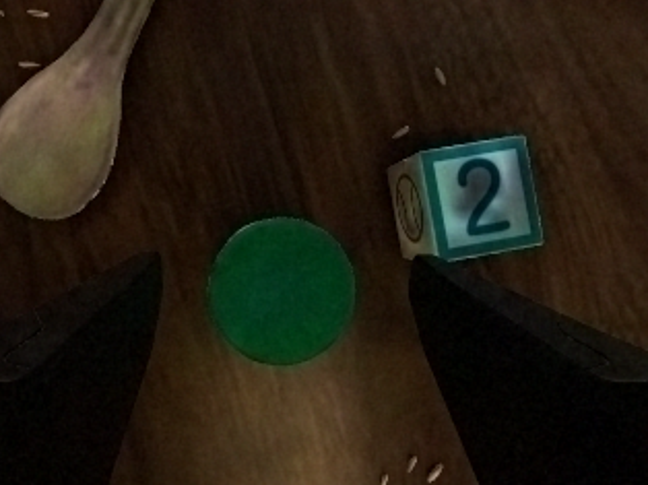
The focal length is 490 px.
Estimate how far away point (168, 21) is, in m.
0.154
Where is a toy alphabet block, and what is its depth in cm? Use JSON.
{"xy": [457, 207], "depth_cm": 12.8}
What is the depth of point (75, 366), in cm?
6.6
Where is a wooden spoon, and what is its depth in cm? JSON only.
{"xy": [29, 170], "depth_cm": 15.0}
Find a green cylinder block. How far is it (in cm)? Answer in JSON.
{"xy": [289, 318], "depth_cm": 9.6}
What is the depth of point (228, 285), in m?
0.095
